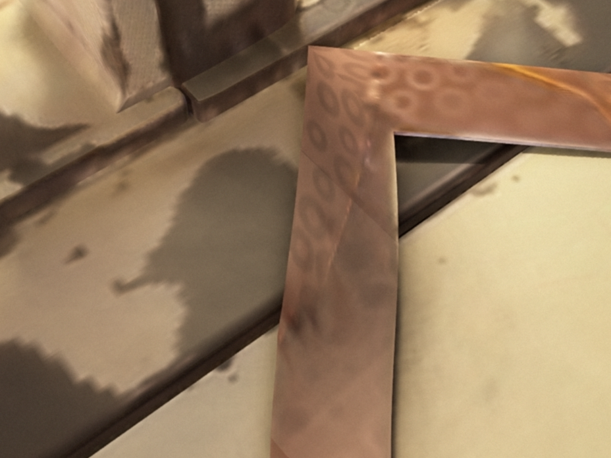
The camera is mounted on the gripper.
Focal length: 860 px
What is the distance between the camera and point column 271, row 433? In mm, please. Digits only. 173
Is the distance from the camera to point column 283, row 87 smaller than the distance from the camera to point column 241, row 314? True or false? false
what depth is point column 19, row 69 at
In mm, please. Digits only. 220
